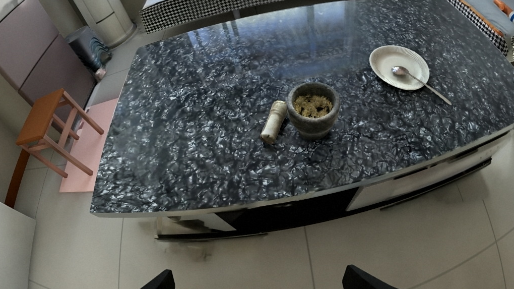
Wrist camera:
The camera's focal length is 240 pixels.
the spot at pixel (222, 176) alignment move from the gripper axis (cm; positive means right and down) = (-5.6, 11.8)
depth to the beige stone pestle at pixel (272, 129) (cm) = 51.4
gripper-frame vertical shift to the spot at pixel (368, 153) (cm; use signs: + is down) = 5.9
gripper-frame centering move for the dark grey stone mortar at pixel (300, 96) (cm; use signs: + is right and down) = (11.0, -5.4)
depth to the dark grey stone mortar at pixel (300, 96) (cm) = 50.1
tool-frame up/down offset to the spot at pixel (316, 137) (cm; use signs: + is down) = 3.4
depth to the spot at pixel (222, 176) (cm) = 50.7
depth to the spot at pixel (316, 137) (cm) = 50.0
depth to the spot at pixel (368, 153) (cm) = 46.1
